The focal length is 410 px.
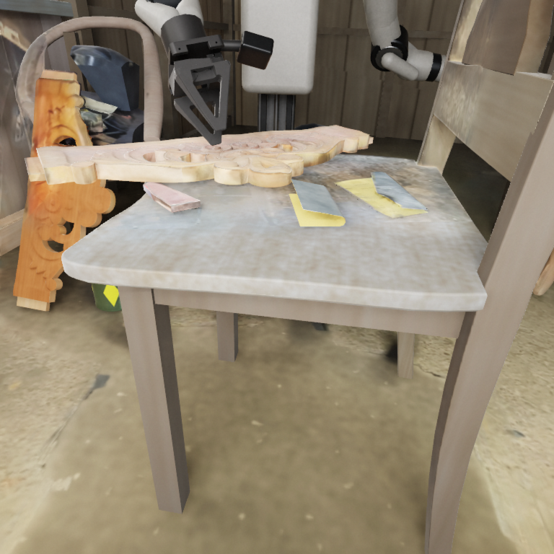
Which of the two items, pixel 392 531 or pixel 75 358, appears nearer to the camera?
pixel 392 531

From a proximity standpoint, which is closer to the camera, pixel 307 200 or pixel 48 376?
pixel 307 200

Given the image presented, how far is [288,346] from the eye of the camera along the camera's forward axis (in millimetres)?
1005

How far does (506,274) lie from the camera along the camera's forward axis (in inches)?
13.94

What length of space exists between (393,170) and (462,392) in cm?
38.5

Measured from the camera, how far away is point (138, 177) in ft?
1.895

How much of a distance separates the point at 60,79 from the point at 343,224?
3.092 ft

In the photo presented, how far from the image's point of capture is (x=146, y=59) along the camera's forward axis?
1261mm

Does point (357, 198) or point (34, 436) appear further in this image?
point (34, 436)

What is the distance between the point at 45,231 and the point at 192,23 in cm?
76.3

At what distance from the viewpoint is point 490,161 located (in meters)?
0.396

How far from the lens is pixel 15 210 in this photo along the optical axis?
1.476 meters

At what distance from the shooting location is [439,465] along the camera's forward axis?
482 millimetres

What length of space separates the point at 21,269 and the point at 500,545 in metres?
1.189

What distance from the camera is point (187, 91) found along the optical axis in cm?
49.5

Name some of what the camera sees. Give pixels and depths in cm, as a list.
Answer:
- small pink sanding block (157,189): 52.8 cm
- yellow sandpaper sheet (356,185): 59.5 cm
- carved wooden panel (284,155): 64.4 cm

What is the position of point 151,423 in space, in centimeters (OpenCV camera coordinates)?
(-16.7, 19.5, 54.9)

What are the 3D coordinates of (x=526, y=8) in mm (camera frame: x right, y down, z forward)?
(220, -237, 363)
